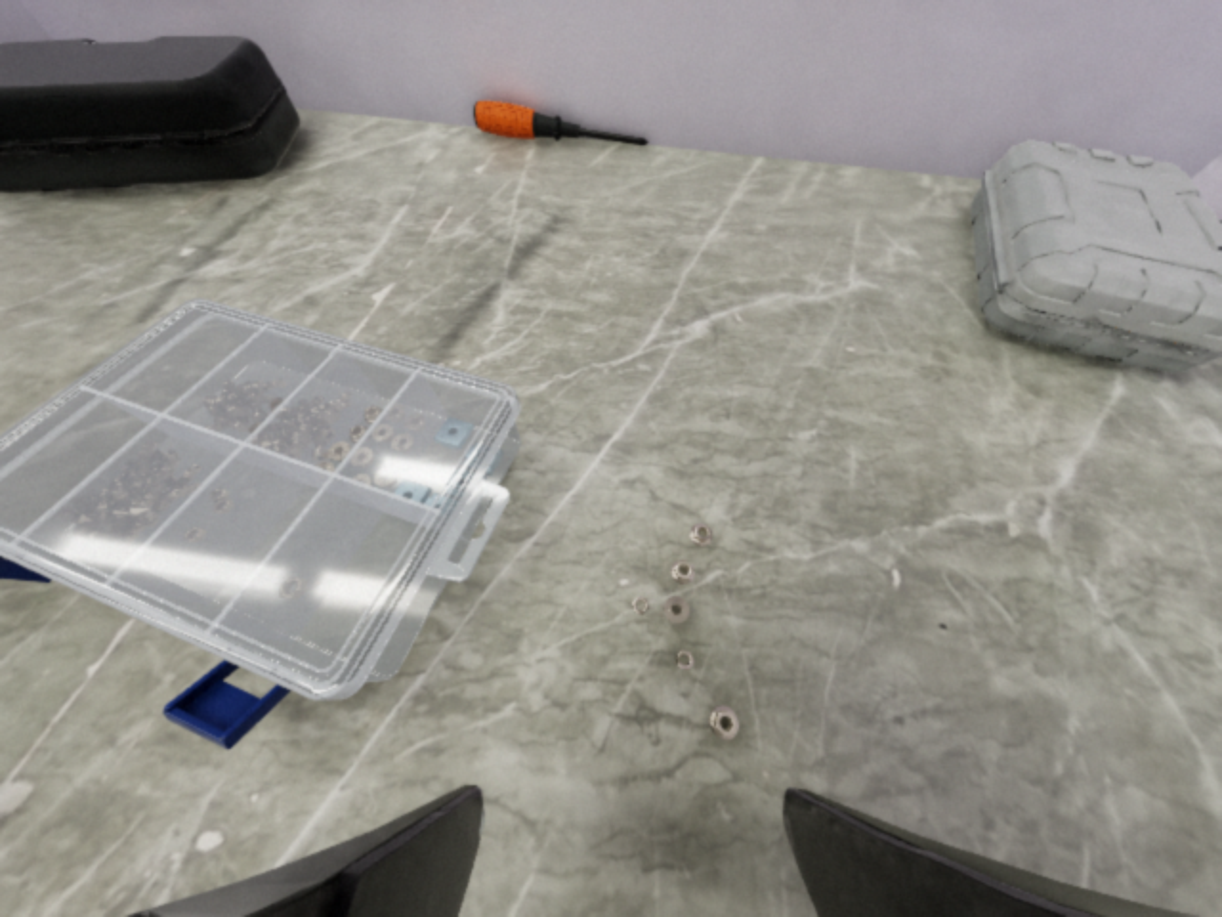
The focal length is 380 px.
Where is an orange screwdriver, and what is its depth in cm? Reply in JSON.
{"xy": [501, 125], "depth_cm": 39.6}
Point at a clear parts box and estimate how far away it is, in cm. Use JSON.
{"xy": [247, 461], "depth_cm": 16.0}
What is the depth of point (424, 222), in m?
0.33
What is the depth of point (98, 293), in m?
0.28
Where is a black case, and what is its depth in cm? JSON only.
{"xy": [222, 98], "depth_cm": 31.6}
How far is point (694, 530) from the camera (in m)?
0.19
